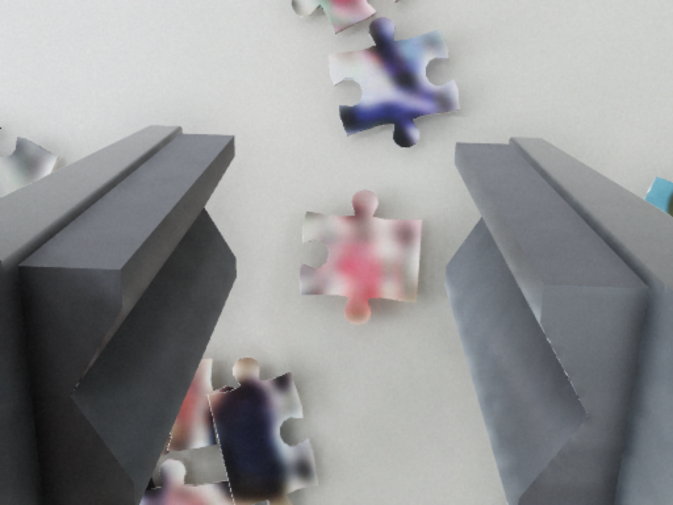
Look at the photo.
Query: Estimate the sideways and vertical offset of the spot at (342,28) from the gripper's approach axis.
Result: Left by 0.1 centimeters, up by 2.4 centimeters.
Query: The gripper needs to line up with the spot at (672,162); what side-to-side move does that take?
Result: Right by 5.7 centimeters.
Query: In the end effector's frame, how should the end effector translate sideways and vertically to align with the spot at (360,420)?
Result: Right by 0.3 centimeters, down by 4.1 centimeters.
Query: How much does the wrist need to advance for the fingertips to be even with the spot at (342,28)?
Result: ~3.5 centimeters.
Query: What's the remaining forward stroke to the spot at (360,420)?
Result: ~1.3 centimeters.
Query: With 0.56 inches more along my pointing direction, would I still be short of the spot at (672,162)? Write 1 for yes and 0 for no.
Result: 1
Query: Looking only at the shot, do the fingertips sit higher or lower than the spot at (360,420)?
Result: Higher.
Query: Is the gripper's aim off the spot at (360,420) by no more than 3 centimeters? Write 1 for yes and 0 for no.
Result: 0
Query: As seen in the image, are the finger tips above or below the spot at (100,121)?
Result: Below.
